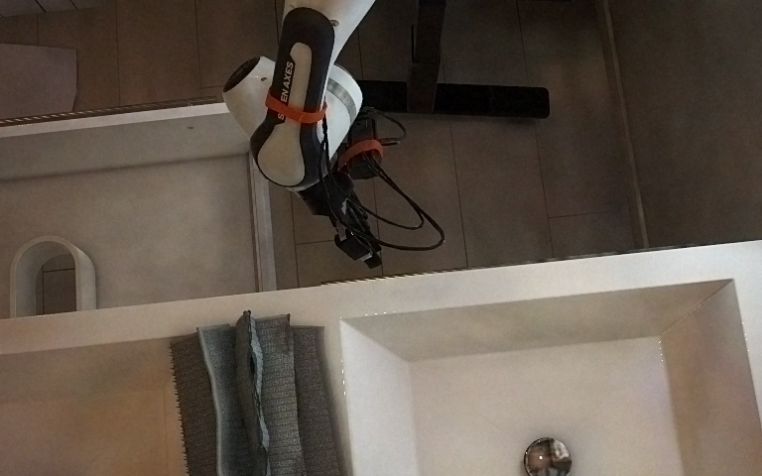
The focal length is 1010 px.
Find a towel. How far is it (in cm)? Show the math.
Pixel: (247, 425)
Edges: (179, 409), (333, 388)
Size in pixels = sqrt((333 - 179)^2 + (409 - 388)^2) = 155 px
Real size ≈ 21.0 cm
Distance from the camera = focal length * real size / size in pixels = 1010 * 21.0 / 155 = 136.8 cm
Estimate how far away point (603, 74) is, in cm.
242.4
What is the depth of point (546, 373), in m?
1.502
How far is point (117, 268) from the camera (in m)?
1.699
